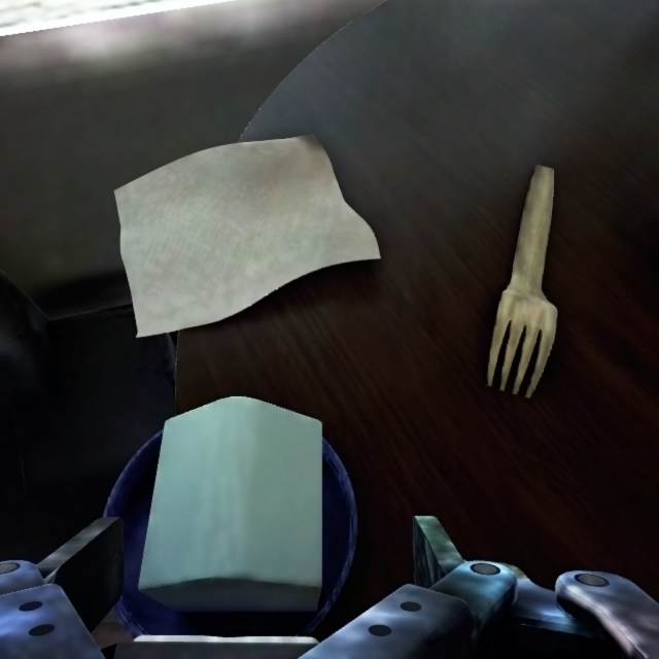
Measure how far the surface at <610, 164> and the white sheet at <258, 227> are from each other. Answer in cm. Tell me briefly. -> About 21.3 centimeters.
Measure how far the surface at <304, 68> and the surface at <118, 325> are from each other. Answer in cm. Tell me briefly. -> About 58.9 centimeters.
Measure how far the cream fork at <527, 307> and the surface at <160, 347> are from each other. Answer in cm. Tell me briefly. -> About 68.5 centimeters.
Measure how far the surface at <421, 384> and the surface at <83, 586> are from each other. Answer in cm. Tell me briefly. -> About 16.3 centimeters.
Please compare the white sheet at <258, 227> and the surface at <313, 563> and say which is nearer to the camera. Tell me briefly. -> The surface at <313, 563>.
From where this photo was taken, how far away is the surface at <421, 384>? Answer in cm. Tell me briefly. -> 25.4 centimeters or so.
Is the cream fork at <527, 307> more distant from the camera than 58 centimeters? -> no
